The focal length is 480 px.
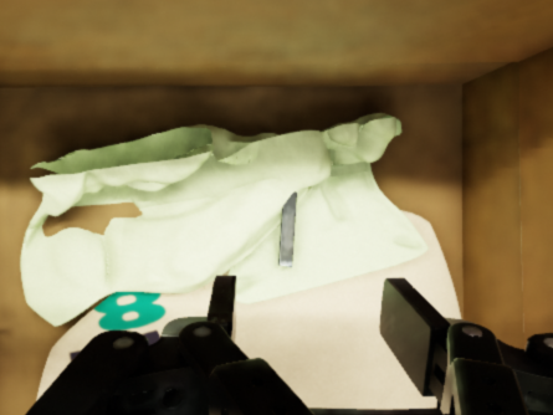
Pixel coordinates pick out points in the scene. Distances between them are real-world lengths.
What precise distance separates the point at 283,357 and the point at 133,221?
0.443ft

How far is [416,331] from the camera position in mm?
143

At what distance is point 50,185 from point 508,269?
28.6 cm

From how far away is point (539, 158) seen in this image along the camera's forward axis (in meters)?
0.274

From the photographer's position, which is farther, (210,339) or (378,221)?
(378,221)

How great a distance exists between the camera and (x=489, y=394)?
0.309 feet

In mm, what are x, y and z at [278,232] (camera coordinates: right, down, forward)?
(1, 17, 324)

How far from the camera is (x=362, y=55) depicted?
0.262 metres

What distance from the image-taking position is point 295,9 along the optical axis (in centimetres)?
19.0

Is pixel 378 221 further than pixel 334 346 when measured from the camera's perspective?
Yes

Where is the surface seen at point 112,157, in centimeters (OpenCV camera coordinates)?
(-10.9, -3.3, 31.7)

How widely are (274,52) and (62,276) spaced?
0.200 m

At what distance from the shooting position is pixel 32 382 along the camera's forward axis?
32.4cm

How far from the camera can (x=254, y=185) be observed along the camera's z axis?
12.27 inches

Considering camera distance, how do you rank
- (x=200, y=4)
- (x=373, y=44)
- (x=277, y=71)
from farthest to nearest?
(x=277, y=71)
(x=373, y=44)
(x=200, y=4)

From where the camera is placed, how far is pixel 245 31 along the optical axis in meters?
0.213

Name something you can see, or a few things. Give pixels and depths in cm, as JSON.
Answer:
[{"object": "grey strip", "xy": [290, 219], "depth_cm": 31.3}, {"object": "pale green cloth", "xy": [224, 196], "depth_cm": 31.5}]

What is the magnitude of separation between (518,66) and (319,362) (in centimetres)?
21.2
